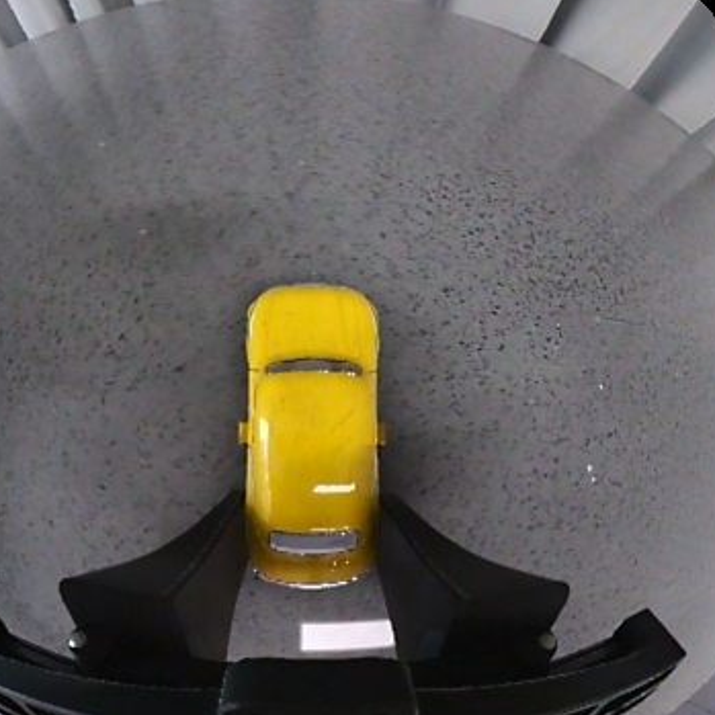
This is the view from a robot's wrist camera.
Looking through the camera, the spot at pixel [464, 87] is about 20.6 cm away.
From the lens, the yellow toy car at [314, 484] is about 9.1 cm away.
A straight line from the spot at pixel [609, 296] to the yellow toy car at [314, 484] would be 19.4 cm long.
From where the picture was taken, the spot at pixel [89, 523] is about 10.7 cm away.
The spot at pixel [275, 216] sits 15.3 cm from the camera.
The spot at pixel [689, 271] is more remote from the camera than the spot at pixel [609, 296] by 3.2 cm.
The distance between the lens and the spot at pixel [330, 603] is 11.8 cm.
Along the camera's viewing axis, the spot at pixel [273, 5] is 21.1 cm out.
